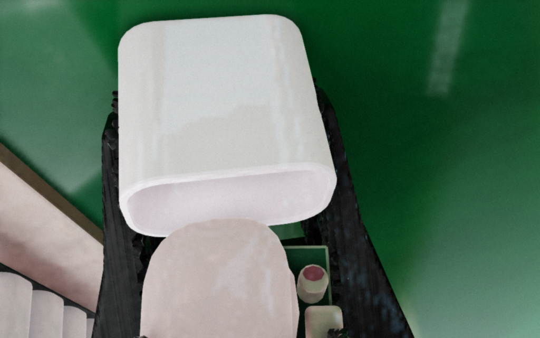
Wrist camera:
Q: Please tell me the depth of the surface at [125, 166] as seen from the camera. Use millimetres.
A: 102 mm
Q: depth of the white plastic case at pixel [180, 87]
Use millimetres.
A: 108 mm
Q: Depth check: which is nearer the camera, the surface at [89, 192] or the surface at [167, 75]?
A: The surface at [167, 75]
